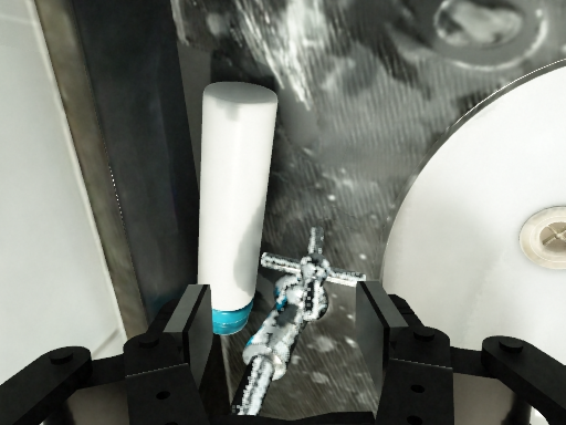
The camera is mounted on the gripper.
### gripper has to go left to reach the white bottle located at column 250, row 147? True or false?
True.

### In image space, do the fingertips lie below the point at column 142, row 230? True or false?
True.

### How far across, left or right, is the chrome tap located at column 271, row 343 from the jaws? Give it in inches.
Roughly 0.2 inches to the left for the chrome tap.

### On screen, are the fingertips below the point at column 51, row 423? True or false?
False.

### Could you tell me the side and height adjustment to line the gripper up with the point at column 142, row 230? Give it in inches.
Translate 3.1 inches to the left and 0.0 inches up.

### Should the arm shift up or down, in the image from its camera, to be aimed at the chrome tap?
Needs to go down.

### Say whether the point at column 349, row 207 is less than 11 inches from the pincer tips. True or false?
True.

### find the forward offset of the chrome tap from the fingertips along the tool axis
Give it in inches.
It's 3.8 inches.

